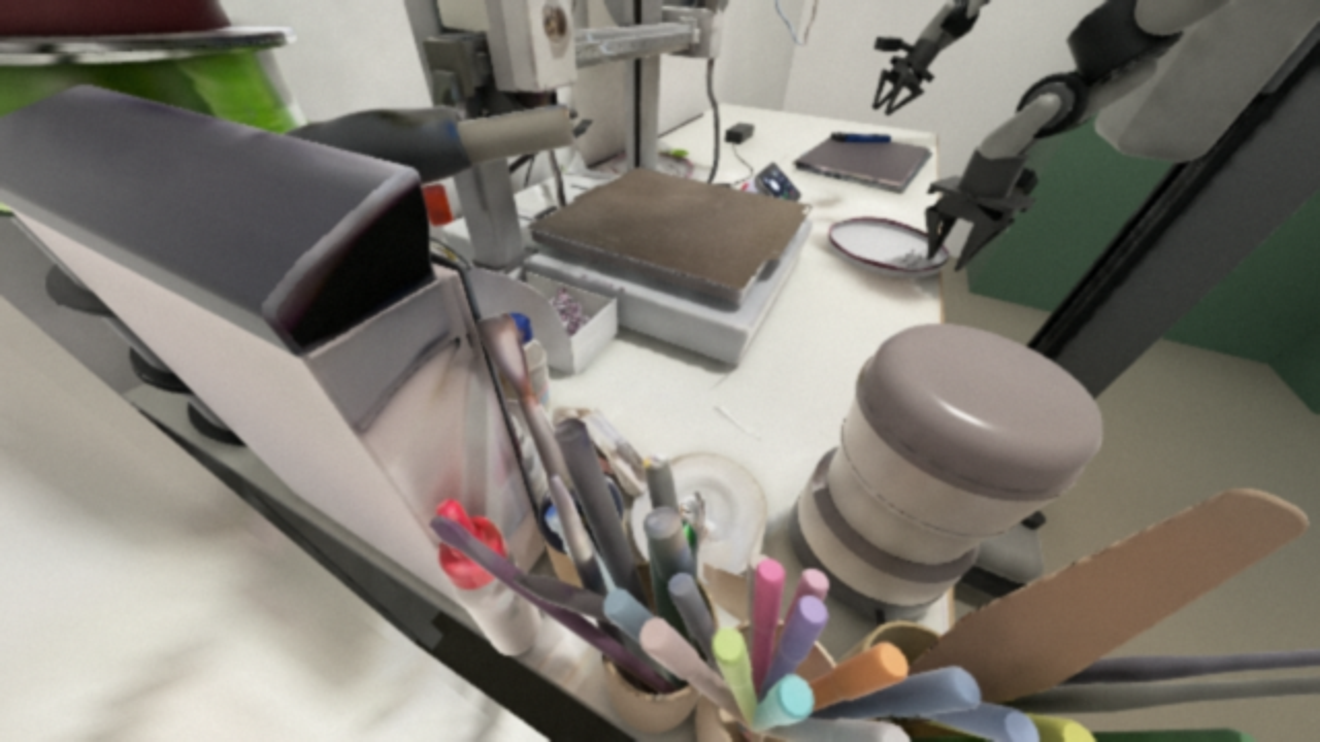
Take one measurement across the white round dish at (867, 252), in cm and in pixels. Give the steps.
Actual span ~ 18.4 cm
Edge pixels: (829, 228), (944, 266)
Span in the image = sqrt((944 - 829)**2 + (266 - 228)**2) = 121 px
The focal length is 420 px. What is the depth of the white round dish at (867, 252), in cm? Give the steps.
Distance = focal length * actual span / span in the image = 420 * 18.4 / 121 = 63.9 cm
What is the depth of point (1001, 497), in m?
0.18
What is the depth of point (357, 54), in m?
0.46
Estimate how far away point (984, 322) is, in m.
1.87
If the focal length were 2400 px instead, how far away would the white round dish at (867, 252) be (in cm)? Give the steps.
Distance = focal length * actual span / span in the image = 2400 * 18.4 / 121 = 365.0 cm
